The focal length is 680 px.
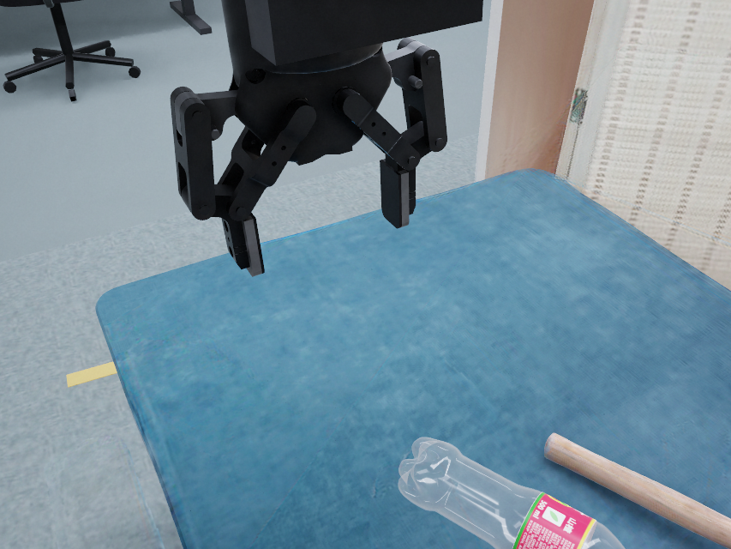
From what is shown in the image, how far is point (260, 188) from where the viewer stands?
343 mm

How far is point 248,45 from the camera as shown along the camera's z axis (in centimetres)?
30.0

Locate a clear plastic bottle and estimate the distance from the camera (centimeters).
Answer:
(542, 526), 53.3 centimeters

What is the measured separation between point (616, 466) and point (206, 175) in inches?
18.40

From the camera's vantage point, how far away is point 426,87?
1.179 feet

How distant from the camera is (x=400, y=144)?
0.371 m

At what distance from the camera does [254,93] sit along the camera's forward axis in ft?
1.039

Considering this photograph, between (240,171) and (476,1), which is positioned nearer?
(476,1)

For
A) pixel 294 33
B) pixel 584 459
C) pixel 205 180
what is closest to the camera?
pixel 294 33

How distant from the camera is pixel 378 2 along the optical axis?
250 millimetres

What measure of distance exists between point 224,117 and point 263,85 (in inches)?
0.97

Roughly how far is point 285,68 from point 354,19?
0.191 feet

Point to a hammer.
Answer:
(620, 477)

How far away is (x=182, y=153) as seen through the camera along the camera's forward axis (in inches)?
12.76

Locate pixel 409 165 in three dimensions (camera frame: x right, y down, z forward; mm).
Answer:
(24, -61, 381)

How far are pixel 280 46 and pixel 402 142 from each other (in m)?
0.139

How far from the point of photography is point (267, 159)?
13.03 inches

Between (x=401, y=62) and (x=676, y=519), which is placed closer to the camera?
(x=401, y=62)

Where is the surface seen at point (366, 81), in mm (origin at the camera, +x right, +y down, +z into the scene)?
(0, -97, 342)
